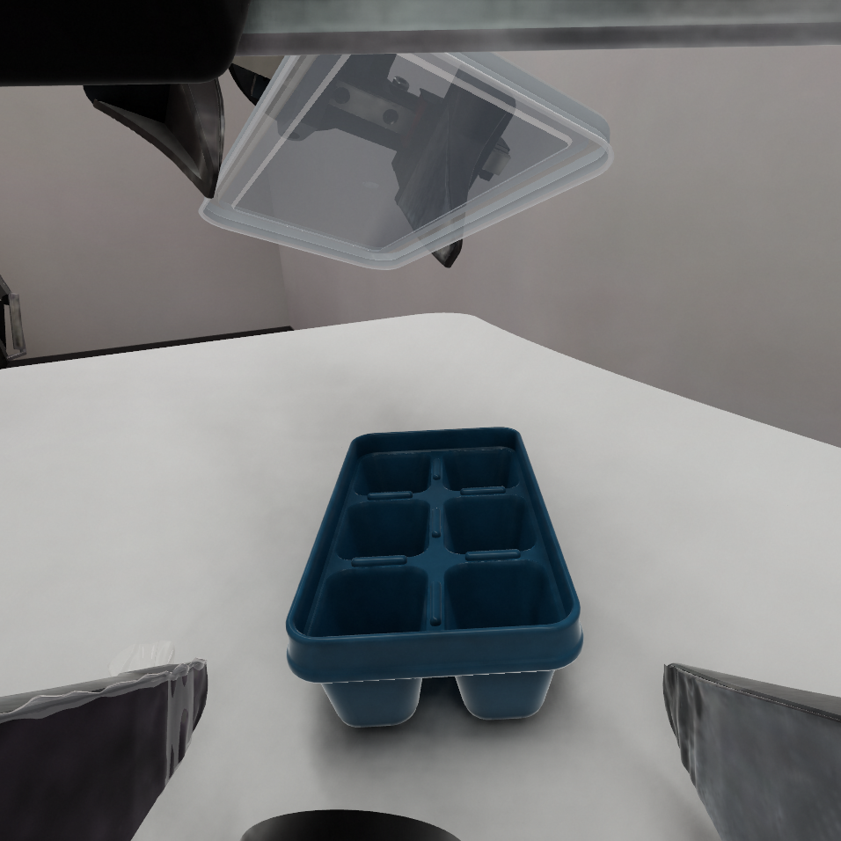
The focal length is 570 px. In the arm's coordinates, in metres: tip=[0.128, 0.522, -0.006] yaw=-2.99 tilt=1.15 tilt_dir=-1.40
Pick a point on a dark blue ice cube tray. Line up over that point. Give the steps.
Dark blue ice cube tray: at (427, 569)
Where the gripper would land: (440, 792)
Offset right in the picture ≈ -0.003 m
Offset up in the picture ≈ 0.041 m
Picture right, in the arm's axes = (cos(yaw), sin(yaw)) = (cos(-2.99), sin(-2.99)) = (-0.989, -0.151)
Picture up, in the arm's axes = (-sin(yaw), cos(yaw)) = (0.151, -0.989)
Move = offset right × picture right + offset up × picture up = -0.003 × (-0.989, -0.151) + 0.041 × (0.151, -0.989) = (0.009, -0.040) m
New position = tip + move = (0.128, 0.522) + (0.009, -0.040) = (0.137, 0.482) m
Distance to move = √(0.009² + (-0.040)²) = 0.041 m
Already lined up (within 0.02 m)? 0.041 ≥ 0.02, so no
